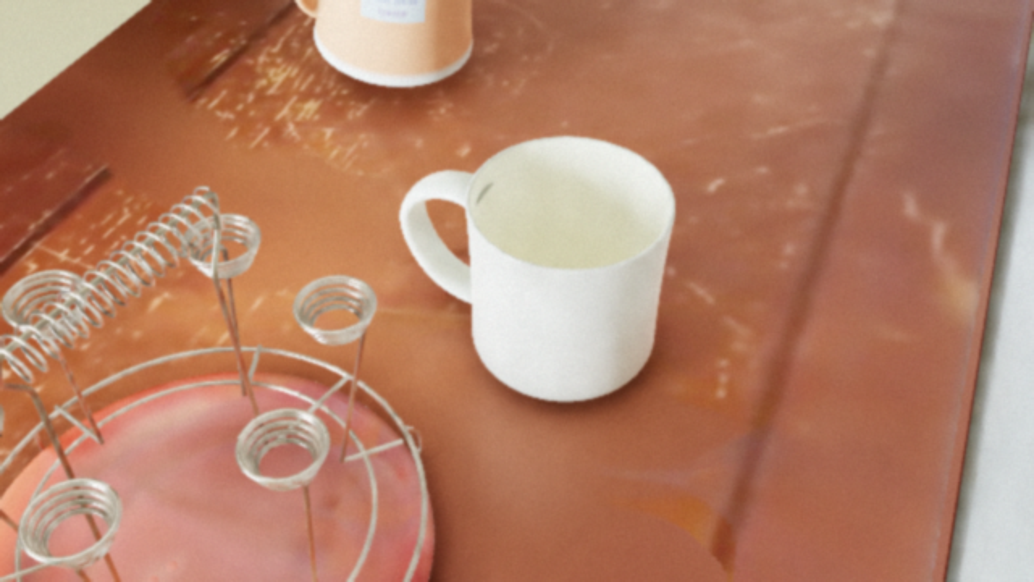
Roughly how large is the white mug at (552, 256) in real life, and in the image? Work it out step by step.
Real size ≈ 12.1 cm
Edge pixels: (514, 145), (601, 395)
Size in the image = √((601 - 514)² + (395 - 145)²) = 265 px
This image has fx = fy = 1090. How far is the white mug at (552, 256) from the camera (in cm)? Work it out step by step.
Distance = focal length · real size / size in the image = 1090 · 12.1 / 265 = 49.8 cm
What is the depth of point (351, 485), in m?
0.47
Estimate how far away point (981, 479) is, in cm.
46.4
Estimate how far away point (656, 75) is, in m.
0.70
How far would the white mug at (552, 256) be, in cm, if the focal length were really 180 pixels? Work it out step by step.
Distance = focal length · real size / size in the image = 180 · 12.1 / 265 = 8.2 cm
